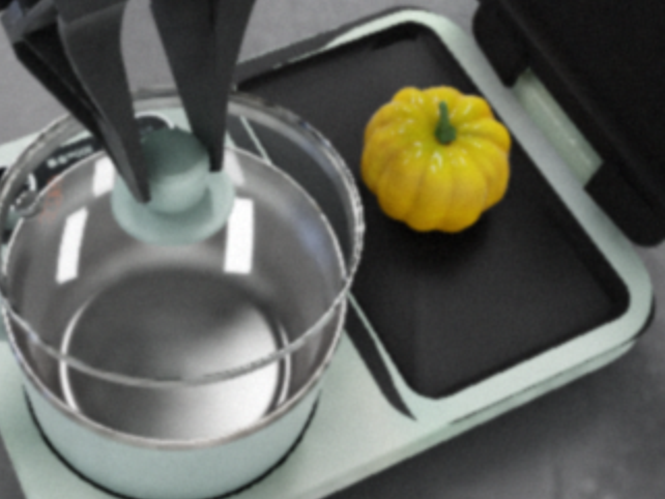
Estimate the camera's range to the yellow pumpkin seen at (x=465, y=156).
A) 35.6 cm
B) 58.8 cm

B

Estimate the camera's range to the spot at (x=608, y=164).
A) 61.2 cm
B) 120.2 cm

A

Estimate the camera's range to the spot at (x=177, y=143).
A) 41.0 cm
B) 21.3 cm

A

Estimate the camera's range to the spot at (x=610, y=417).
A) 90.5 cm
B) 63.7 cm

B

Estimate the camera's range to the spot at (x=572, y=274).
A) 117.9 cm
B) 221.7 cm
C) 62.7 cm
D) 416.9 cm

C

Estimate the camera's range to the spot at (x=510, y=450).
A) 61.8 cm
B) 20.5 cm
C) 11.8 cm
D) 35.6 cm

A

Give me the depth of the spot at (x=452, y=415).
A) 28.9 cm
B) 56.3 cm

B

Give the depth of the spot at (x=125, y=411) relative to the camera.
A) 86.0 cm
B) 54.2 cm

B

